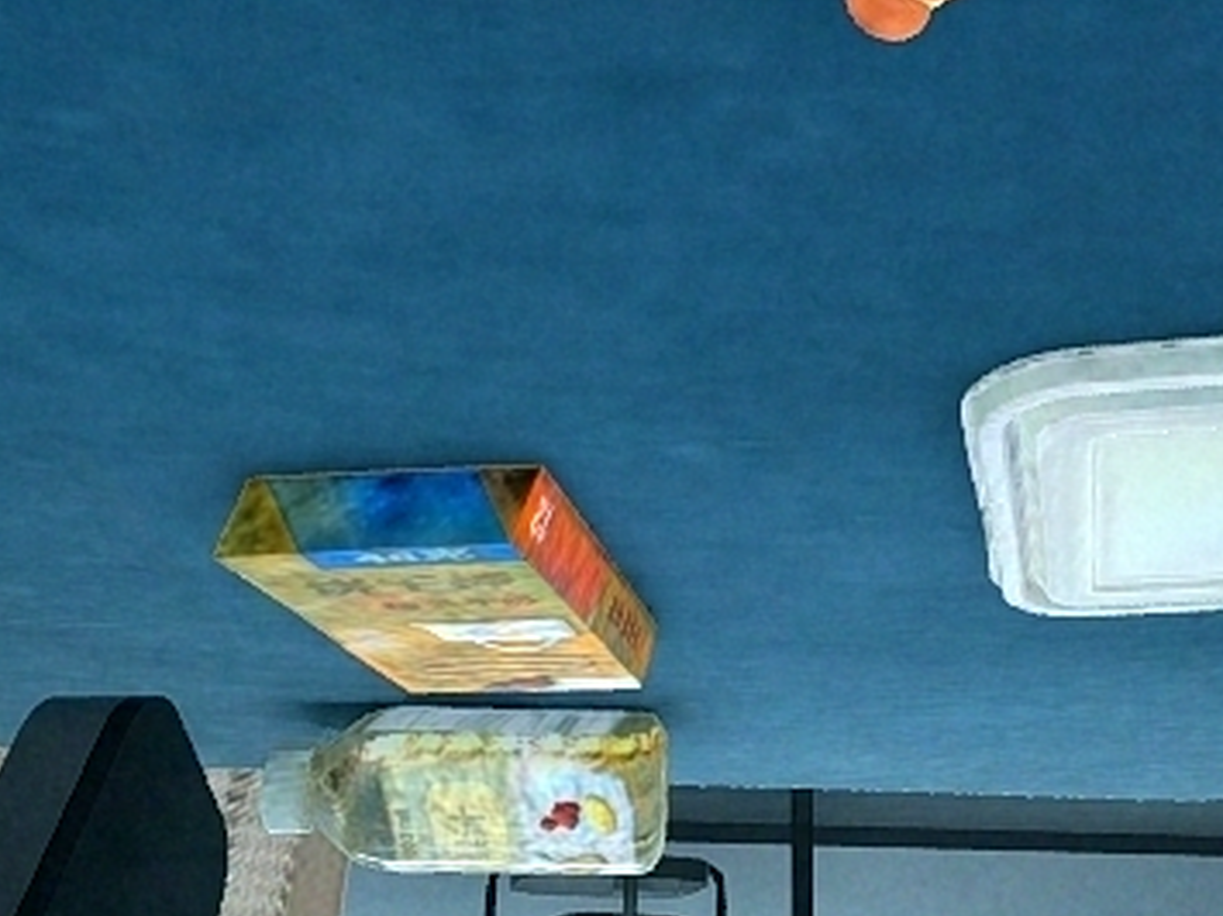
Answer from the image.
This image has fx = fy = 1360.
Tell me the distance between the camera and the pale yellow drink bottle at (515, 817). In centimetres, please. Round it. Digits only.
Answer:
58
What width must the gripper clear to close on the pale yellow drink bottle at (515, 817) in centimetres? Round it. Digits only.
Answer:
7
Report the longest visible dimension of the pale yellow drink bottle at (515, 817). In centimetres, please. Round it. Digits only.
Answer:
16
